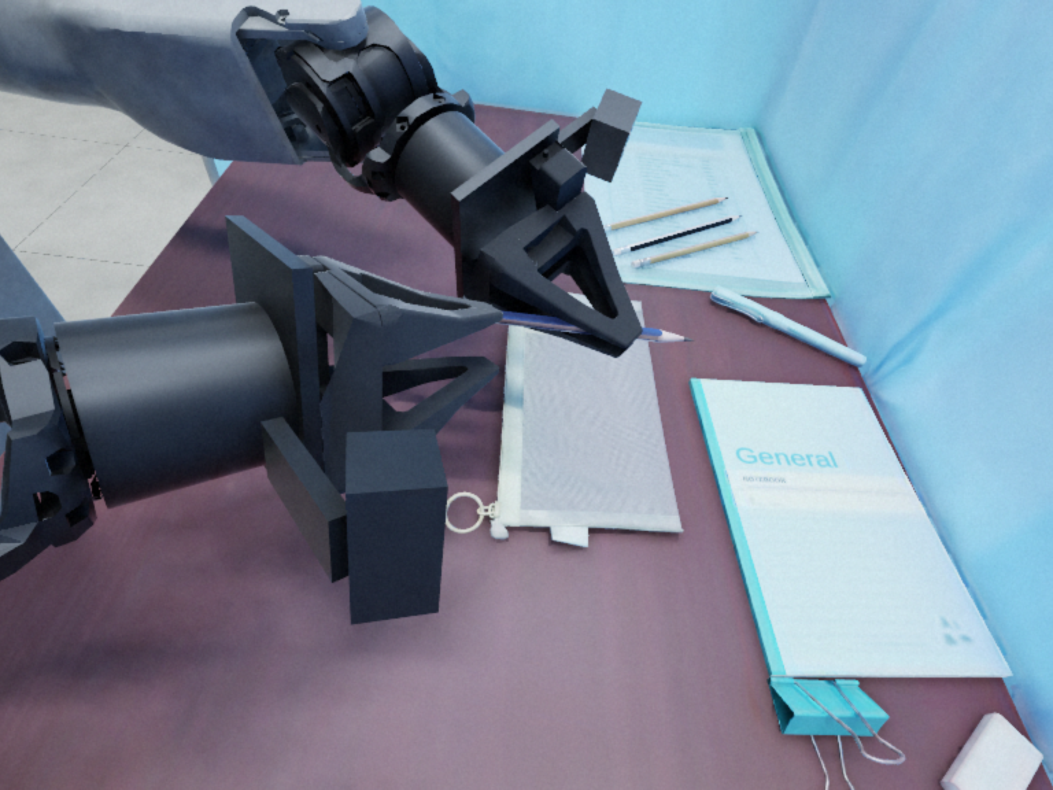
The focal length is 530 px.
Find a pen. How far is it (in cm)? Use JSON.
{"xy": [821, 343], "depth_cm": 45.5}
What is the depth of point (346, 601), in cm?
29.1
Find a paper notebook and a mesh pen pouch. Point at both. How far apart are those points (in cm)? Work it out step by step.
Paper notebook: pixel (861, 556), depth ≈ 33.7 cm
Mesh pen pouch: pixel (594, 469), depth ≈ 35.3 cm
Offset across the image ≈ 17.5 cm
Depth offset = 35.3 − 33.7 = 1.6 cm
Total distance = √(offset across the image² + depth offset²) = √(17.5² + 1.6²) = 17.6 cm
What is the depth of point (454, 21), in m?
0.618
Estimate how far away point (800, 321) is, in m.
0.484
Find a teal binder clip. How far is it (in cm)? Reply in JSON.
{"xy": [820, 705], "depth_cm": 26.8}
